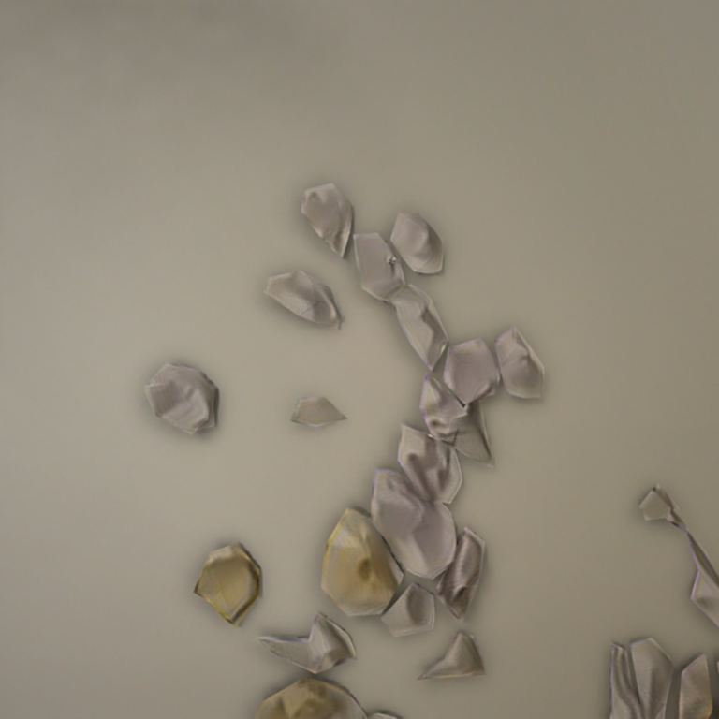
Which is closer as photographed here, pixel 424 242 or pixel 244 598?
pixel 244 598

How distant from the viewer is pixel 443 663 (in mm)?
264

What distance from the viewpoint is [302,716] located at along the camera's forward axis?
0.26 meters

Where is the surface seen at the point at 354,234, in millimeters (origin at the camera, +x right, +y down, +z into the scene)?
(-2, -55, 293)

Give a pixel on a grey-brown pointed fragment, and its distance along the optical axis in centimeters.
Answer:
[471,442], 27.8 centimeters

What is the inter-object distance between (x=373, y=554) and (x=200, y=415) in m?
0.09

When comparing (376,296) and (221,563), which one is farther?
(376,296)

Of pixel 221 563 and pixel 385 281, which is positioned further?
pixel 385 281

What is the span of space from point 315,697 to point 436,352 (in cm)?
14.6

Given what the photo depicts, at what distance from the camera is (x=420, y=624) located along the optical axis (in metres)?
0.27

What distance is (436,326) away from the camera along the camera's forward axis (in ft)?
0.94

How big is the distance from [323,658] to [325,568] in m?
0.04

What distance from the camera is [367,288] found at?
28.8cm

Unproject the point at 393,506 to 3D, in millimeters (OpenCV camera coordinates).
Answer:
(14, 59, 270)

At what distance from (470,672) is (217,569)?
108 millimetres

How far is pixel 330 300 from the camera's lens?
0.29 metres

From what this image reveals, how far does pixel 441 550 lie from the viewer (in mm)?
268

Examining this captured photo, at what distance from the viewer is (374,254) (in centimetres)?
29.1
